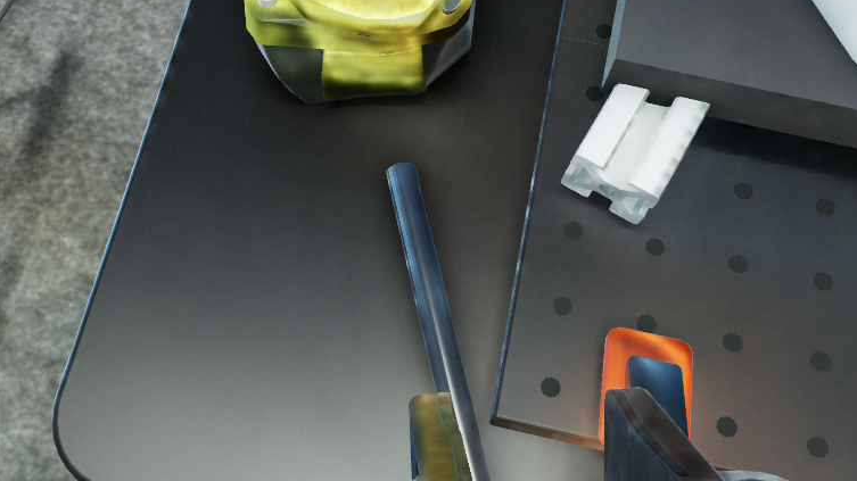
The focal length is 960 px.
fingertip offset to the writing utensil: 0.7 cm left, 0.9 cm up, 15.1 cm forward
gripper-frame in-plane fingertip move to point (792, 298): 10.8 cm right, 1.4 cm down
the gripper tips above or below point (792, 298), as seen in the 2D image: below
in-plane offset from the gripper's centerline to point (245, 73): 6.4 cm left, 5.1 cm up
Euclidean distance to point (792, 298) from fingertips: 16.7 cm
